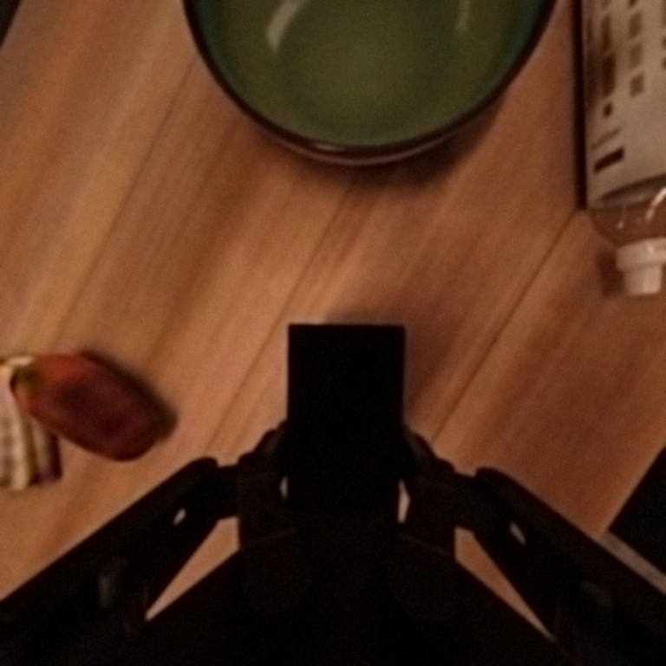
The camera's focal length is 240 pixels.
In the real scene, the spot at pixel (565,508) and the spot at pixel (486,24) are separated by 0.343 m, point to point.
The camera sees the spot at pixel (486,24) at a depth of 0.152 m.
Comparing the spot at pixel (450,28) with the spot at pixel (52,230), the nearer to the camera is the spot at pixel (450,28).
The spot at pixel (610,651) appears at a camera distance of 0.048 m.
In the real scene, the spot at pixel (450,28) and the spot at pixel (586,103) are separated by 0.105 m, point to point.
